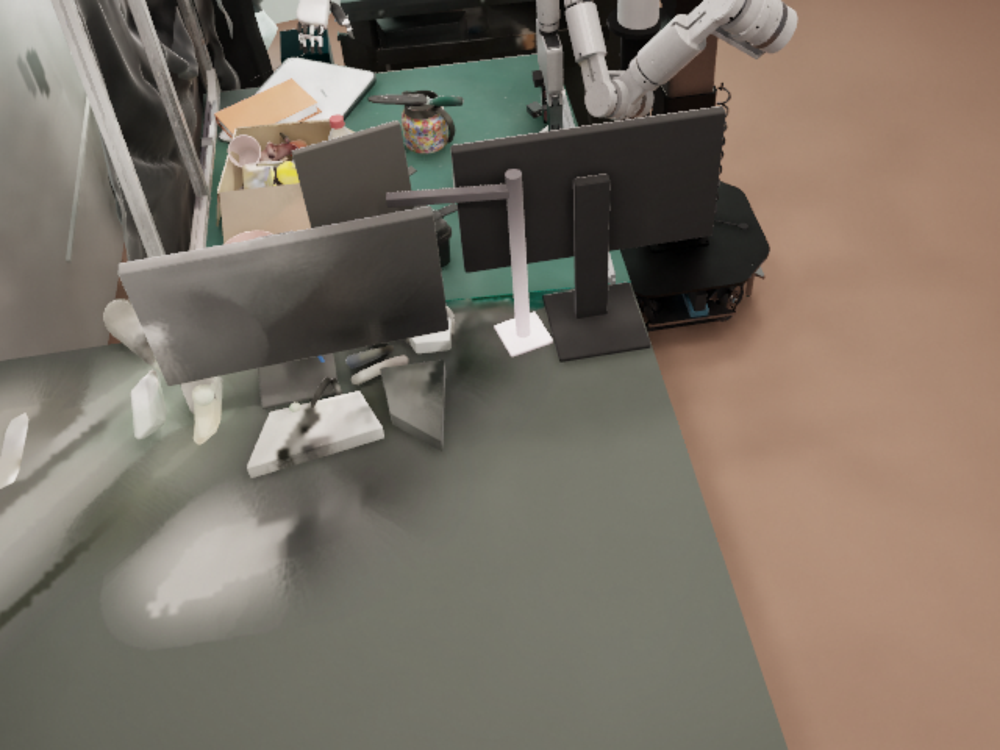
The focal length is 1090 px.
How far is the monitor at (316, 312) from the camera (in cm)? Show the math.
True size ≈ 57.7 cm
Endpoints: (150, 344), (443, 288)
Apparent size = √((443 - 150)² + (344 - 288)²) = 298 px
Distance from the camera = focal length × true size / apparent size = 1090 × 57.7 / 298 = 211.1 cm
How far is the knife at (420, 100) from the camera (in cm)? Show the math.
True size ≈ 25.4 cm
Endpoints: (368, 100), (464, 100)
Apparent size = 464 - 368 = 96 px
Distance from the camera = focal length × true size / apparent size = 1090 × 25.4 / 96 = 288.4 cm
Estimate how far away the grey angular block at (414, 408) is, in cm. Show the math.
True size ≈ 11.2 cm
Endpoints: (389, 412), (443, 405)
Apparent size = √((443 - 389)² + (412 - 405)²) = 54 px
Distance from the camera = focal length × true size / apparent size = 1090 × 11.2 / 54 = 226.1 cm
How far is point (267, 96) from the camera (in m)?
2.98
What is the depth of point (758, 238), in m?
3.25
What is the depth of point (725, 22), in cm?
227.5
